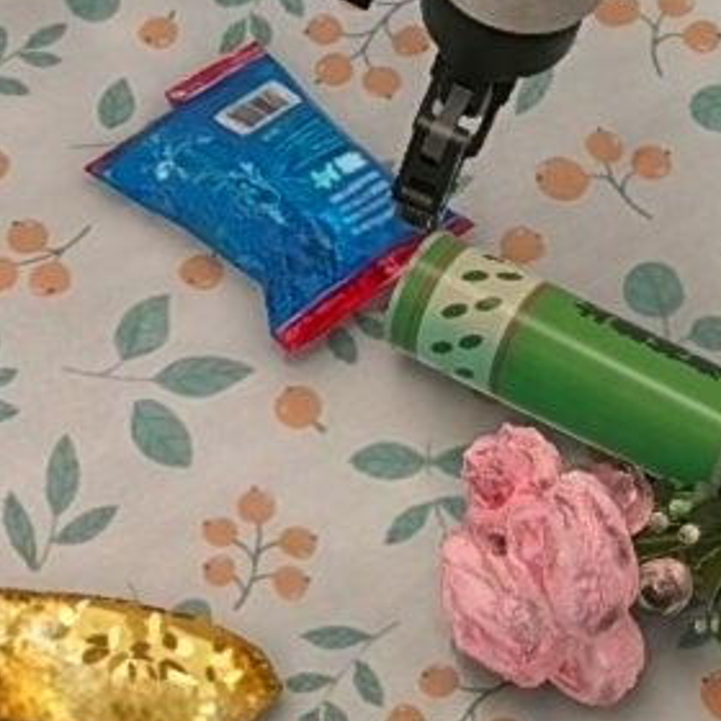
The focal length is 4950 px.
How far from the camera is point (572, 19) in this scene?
2.241 m

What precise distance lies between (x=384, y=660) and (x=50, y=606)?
16.7 cm

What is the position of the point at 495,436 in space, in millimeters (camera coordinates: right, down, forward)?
(66, 37, 2414)

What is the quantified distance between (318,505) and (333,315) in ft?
0.355

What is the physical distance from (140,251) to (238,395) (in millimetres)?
107

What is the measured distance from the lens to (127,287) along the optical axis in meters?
2.578

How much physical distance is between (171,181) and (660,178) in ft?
0.852

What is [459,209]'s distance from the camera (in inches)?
102.74

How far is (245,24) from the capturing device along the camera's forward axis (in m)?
2.684

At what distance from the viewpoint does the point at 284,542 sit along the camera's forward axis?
248.5cm

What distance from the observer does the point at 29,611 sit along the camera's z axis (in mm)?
2423

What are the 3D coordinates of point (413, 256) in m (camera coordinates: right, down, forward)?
(0.027, -0.053, 2.508)

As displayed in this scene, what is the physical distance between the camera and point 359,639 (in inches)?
96.49

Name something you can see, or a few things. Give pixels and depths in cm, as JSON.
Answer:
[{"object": "green chips can", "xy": [487, 312], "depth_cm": 249.1}, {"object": "golden snack packet", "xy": [27, 683], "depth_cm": 240.8}, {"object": "blue snack bag", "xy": [266, 184], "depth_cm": 258.2}, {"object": "pink roses", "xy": [542, 557], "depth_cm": 236.3}]

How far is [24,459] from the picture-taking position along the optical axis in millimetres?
2513
